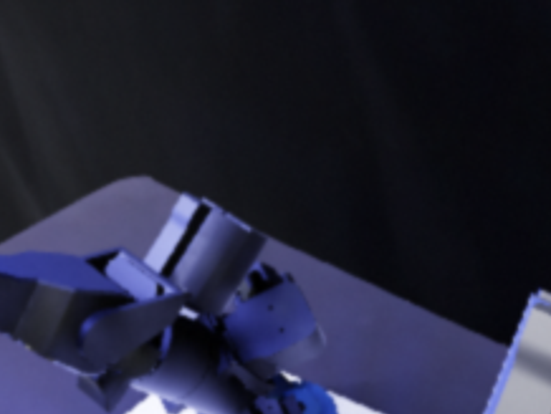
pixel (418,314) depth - 129 cm
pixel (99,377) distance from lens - 93 cm
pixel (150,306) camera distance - 90 cm
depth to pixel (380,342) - 126 cm
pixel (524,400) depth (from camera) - 43 cm
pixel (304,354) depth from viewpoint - 100 cm
